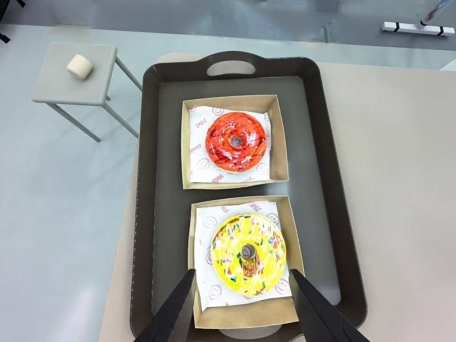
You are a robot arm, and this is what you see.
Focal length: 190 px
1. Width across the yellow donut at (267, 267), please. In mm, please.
94 millimeters.
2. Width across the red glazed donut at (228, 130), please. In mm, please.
90 millimeters.
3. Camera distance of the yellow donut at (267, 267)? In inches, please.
8.9 inches.
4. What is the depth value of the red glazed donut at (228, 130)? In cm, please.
27.0 centimeters.
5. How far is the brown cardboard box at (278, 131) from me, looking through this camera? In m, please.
0.278 meters.
